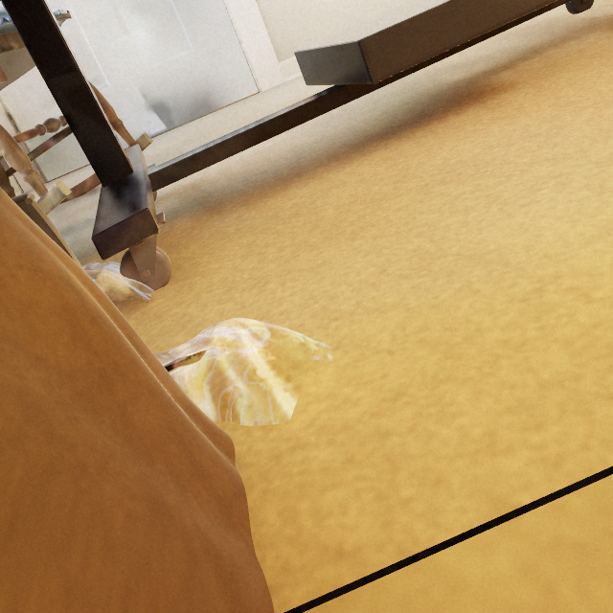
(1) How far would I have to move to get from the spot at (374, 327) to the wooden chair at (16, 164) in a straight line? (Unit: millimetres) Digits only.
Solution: 1053
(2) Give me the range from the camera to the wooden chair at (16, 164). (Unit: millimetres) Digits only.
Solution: 1239
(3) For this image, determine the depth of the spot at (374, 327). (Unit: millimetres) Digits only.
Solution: 479
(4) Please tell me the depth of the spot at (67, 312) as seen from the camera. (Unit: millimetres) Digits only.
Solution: 324
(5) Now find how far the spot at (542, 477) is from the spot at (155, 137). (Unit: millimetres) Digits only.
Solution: 2275
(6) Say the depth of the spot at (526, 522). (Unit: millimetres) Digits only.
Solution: 283
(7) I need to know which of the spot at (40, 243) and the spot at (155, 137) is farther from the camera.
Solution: spot at (155, 137)
